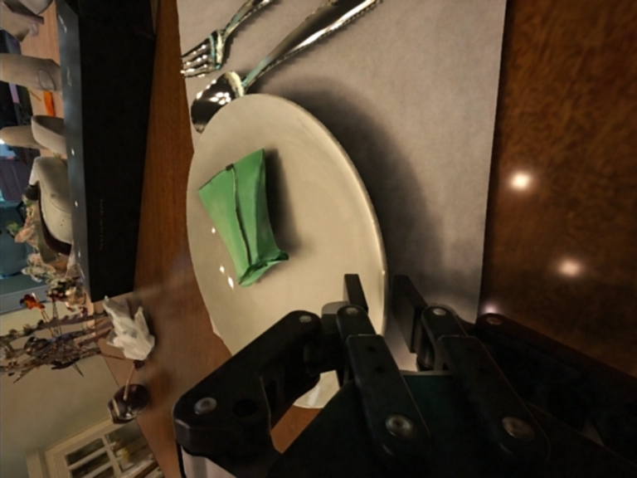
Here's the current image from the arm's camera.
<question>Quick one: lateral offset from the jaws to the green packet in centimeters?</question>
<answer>7.5 cm to the left.</answer>
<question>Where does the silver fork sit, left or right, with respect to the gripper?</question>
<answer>Left.</answer>
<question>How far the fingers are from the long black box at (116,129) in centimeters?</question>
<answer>Roughly 37.6 cm.</answer>
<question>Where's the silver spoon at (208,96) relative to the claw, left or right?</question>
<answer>Left.</answer>
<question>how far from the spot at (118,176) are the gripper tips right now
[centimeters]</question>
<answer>Roughly 40.2 cm.</answer>
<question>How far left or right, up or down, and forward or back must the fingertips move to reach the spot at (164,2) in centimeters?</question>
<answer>18.0 cm to the left, 20.8 cm up, 21.9 cm forward.</answer>
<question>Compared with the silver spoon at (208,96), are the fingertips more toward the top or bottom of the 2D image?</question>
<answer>Bottom.</answer>
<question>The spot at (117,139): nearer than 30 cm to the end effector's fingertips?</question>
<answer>No.</answer>
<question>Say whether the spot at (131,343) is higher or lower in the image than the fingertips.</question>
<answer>Lower.</answer>
